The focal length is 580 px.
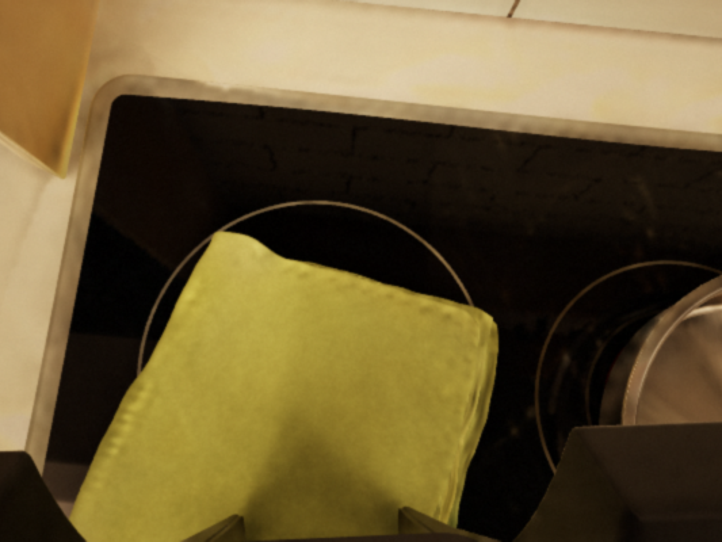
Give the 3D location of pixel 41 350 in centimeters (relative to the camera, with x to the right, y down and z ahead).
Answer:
(-9.7, 2.4, 17.1)

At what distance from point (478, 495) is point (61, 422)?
12.3 centimetres

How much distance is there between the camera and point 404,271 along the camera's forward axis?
17.9 cm

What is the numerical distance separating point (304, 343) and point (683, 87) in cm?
15.5

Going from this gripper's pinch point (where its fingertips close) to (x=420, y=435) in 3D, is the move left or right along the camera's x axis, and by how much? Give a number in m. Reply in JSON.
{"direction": "right", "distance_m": 0.027}

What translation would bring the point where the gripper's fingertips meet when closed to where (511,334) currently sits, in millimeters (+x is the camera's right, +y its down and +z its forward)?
(56, -49, 23)

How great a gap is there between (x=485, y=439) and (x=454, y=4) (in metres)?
0.14

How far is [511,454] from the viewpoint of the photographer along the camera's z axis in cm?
17.1

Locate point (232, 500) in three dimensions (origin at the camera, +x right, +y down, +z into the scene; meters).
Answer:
(-0.035, 0.063, 0.157)

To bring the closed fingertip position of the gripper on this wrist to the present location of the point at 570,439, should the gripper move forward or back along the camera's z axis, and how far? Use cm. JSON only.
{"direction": "back", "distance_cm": 10.0}

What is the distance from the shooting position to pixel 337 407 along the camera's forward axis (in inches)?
6.41

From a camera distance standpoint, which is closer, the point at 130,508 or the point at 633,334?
the point at 130,508

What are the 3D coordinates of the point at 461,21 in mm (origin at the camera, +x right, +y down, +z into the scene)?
(35, -86, 201)

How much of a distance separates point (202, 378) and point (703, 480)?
5.25 inches

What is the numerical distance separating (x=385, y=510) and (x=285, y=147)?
0.370 feet

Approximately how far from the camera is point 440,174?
186 millimetres

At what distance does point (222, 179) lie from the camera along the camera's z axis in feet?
0.59

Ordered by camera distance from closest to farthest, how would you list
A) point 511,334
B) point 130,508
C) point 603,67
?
point 130,508
point 511,334
point 603,67

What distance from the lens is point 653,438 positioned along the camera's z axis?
0.05 meters

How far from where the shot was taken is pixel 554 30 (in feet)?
0.66

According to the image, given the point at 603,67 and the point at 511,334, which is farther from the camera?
the point at 603,67

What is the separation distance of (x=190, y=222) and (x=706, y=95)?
0.584ft

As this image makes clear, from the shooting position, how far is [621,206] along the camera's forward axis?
0.615 feet

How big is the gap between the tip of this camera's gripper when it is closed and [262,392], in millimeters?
39

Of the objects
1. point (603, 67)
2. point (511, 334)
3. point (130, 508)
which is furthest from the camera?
point (603, 67)

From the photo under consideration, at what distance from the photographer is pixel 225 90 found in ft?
0.61

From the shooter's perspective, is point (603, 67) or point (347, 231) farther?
point (603, 67)
